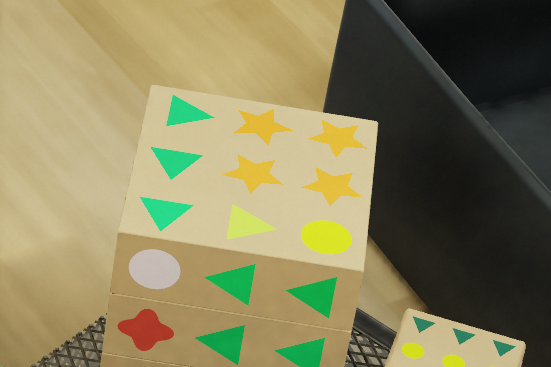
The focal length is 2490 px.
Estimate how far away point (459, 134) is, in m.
0.69
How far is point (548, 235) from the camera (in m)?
0.66
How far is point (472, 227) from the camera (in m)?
0.69
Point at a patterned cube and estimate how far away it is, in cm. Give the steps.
Position in the image: (289, 193)
Edges: (119, 224), (364, 257)
Size in pixels = √((364 - 119)² + (257 - 224)²) = 247 px
Actual size ≈ 5.5 cm
Depth = focal length × actual size / size in pixels = 2490 × 5.5 / 247 = 55.4 cm
